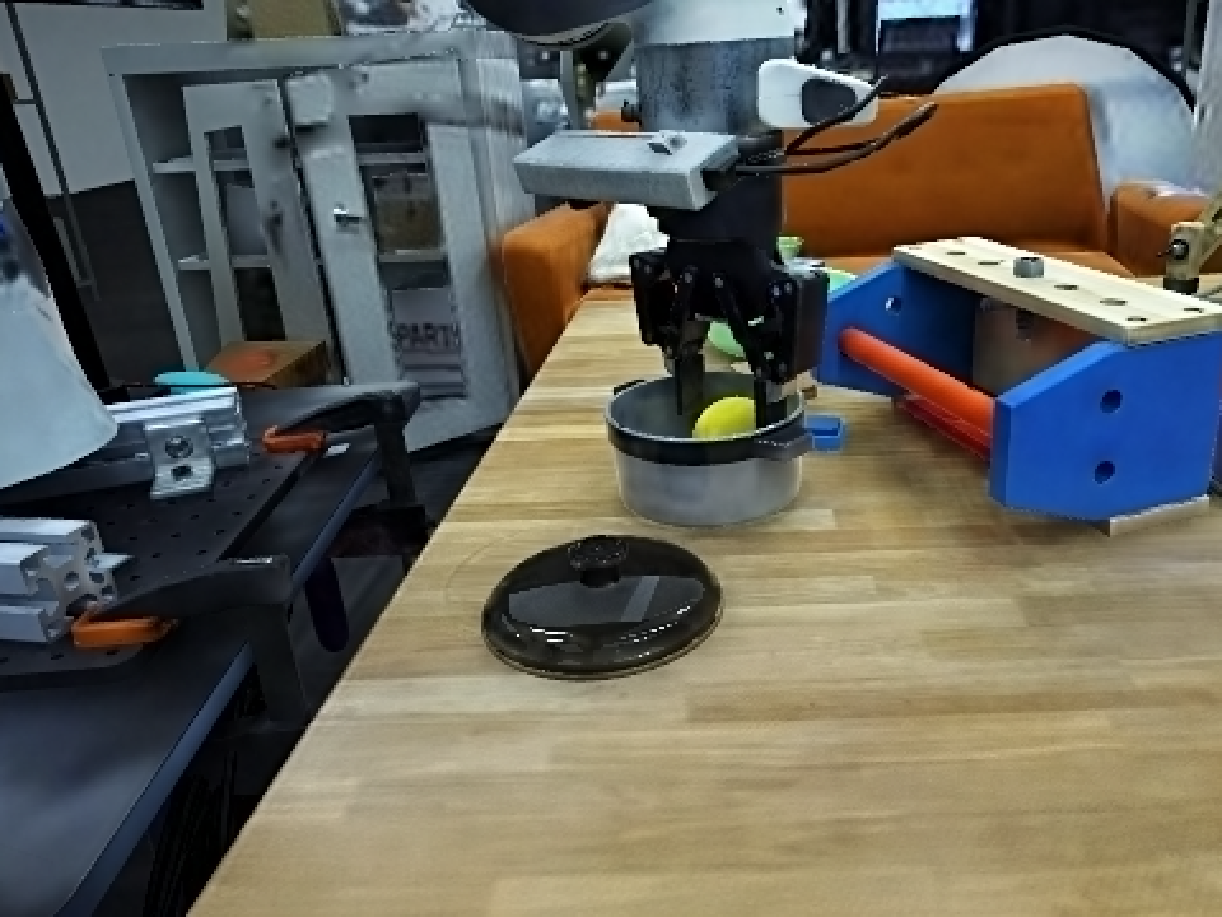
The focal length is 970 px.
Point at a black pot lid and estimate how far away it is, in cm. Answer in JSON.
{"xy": [607, 582], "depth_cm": 48.6}
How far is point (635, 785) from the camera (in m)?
0.380
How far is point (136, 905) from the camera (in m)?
1.307
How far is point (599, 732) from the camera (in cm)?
41.1
